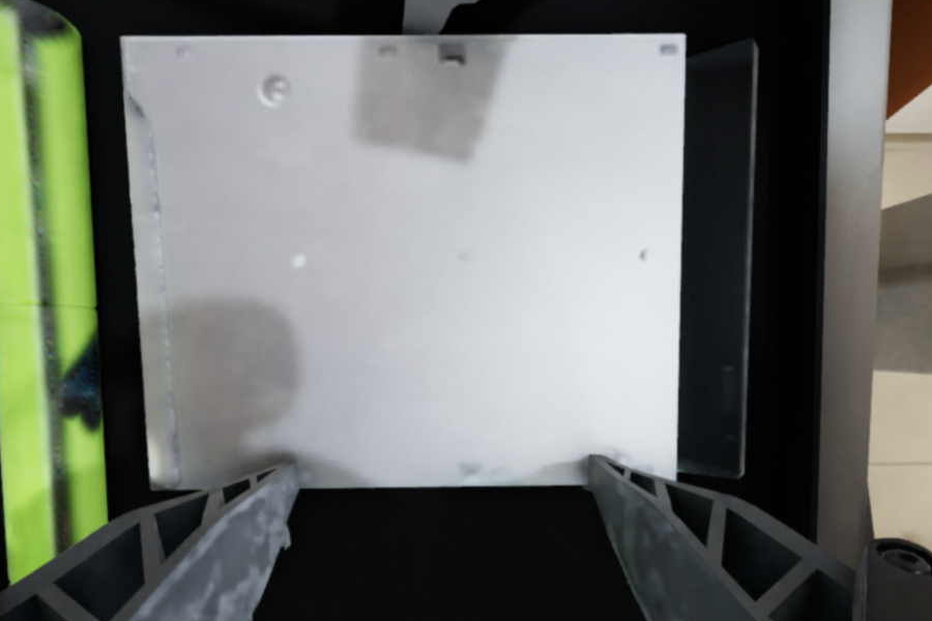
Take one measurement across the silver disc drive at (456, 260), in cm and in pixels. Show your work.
Actual span ≈ 14.3 cm
Endpoints: (134, 263), (751, 259)
Span in pixels = √((751 - 134)² + (263 - 259)²) = 617 px
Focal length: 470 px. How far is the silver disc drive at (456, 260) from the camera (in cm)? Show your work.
Depth = focal length × actual span / span in pixels = 470 × 14.3 / 617 = 10.9 cm
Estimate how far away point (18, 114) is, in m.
0.102
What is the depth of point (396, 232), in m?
0.109
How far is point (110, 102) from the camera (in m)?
0.118
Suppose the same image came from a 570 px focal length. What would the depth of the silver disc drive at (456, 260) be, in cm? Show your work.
Depth = focal length × actual span / span in pixels = 570 × 14.3 / 617 = 13.2 cm
